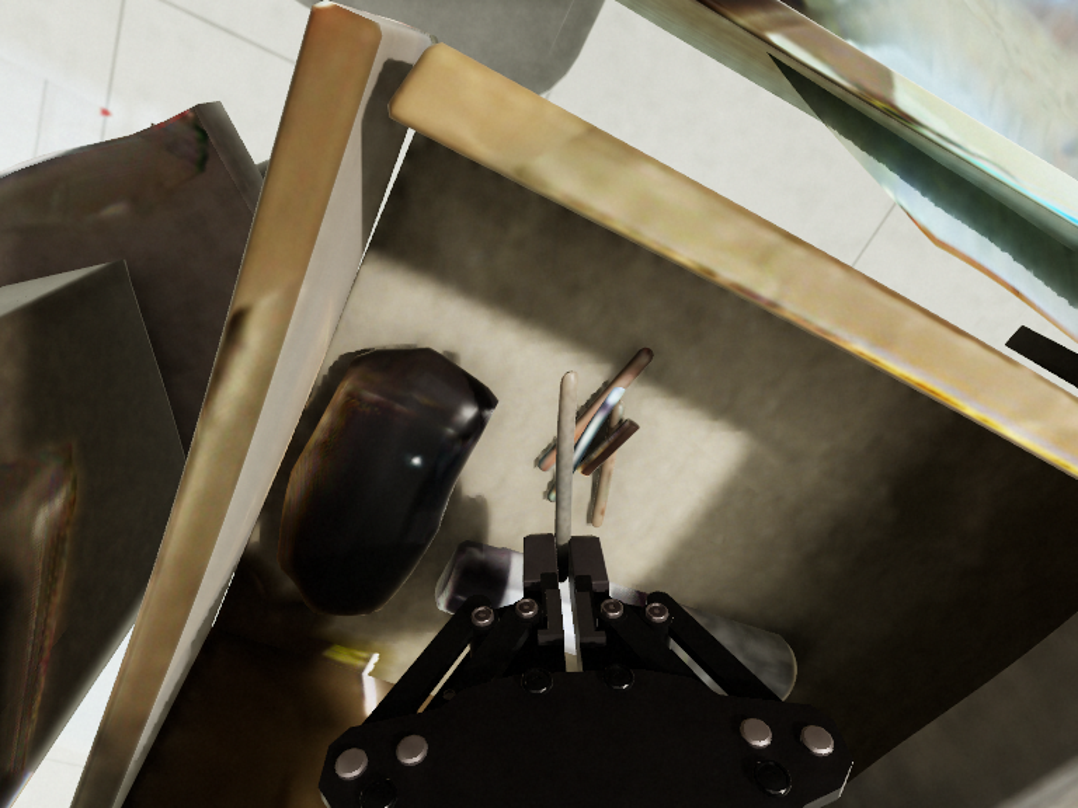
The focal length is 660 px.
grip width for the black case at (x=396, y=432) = 0.05 meters
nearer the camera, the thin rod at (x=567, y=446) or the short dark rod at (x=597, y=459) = the thin rod
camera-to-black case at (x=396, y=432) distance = 0.18 meters
